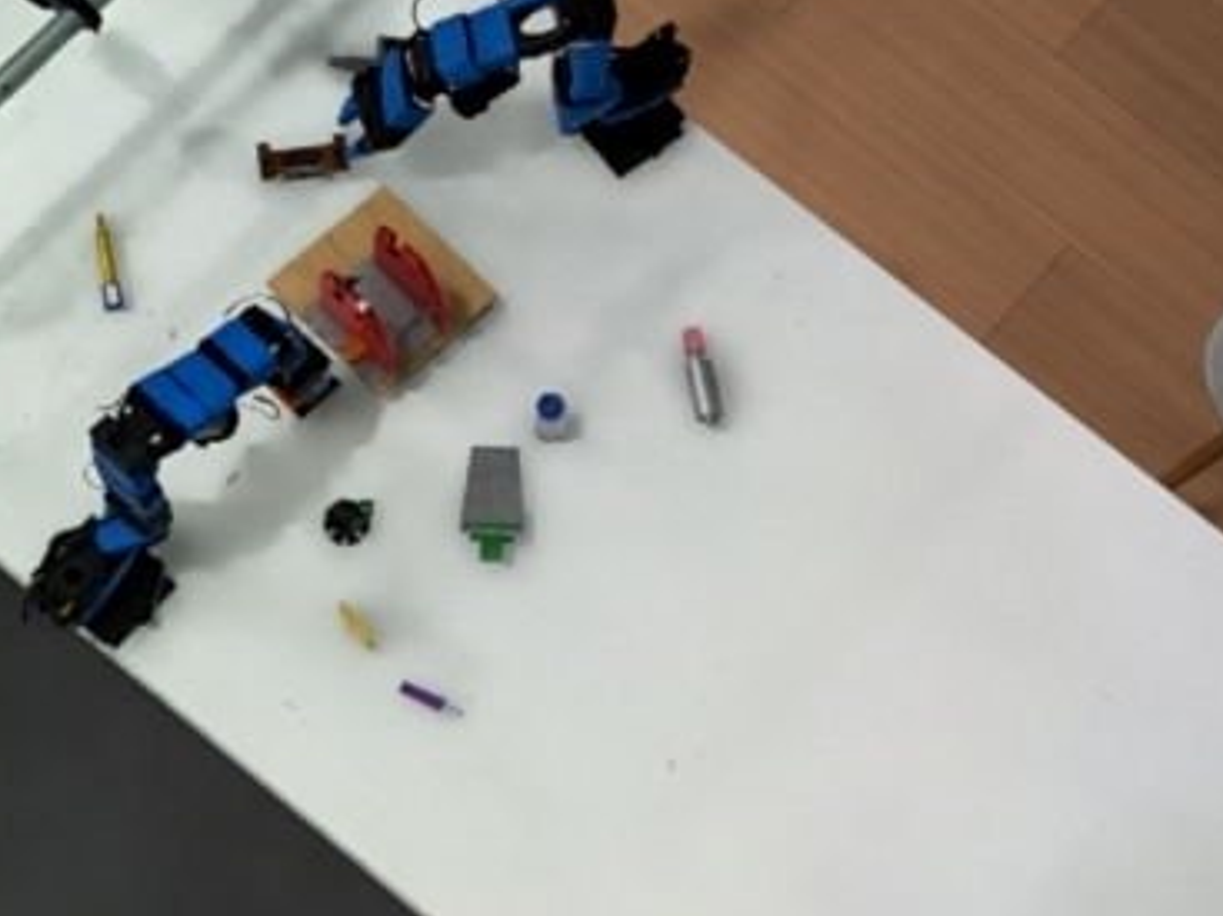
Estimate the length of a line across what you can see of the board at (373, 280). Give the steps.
Physical size ≈ 15.3 cm
Edges: (326, 233), (442, 349)
Size in pixels = sqrt((442 - 326)^2 + (349 - 233)^2) = 164 px
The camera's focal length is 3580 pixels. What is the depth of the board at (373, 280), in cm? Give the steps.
Depth = focal length * physical size / size in pixels = 3580 * 15.3 / 164 = 334.0 cm
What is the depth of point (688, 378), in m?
3.236
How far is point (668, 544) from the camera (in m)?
3.191
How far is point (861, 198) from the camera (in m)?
4.172
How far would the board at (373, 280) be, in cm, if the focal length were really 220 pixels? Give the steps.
Depth = focal length * physical size / size in pixels = 220 * 15.3 / 164 = 20.5 cm
